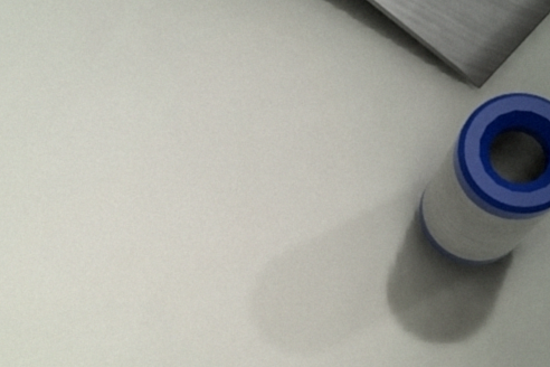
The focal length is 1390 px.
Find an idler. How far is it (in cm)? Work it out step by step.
Location: (501, 141)
Endpoints: (456, 136), (540, 221)
Span in the image = √((540 - 456)² + (221 - 136)²) = 120 px
Physical span ≈ 2.6 cm
Distance = focal length × physical span / span in the image = 1390 × 2.6 / 120 = 30.1 cm
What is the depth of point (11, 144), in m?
0.349
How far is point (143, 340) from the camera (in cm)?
33.8
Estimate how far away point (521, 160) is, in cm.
30.8
